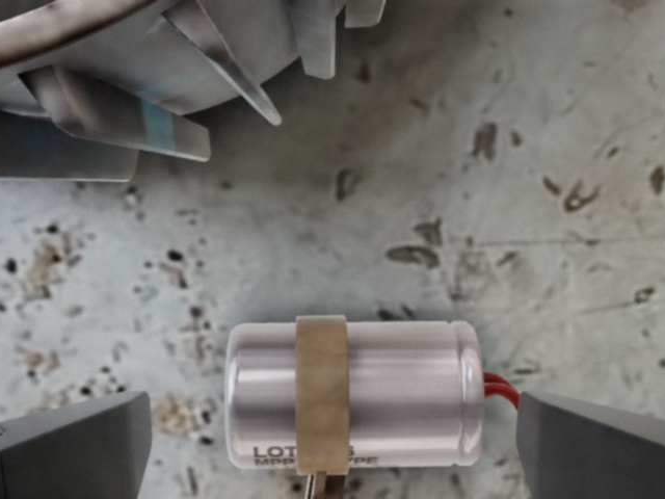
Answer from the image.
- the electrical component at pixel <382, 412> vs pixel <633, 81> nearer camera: The electrical component at pixel <382, 412>.
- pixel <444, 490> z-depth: 18.8 cm.
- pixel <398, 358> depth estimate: 15.8 cm.
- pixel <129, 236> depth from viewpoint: 18.0 cm.
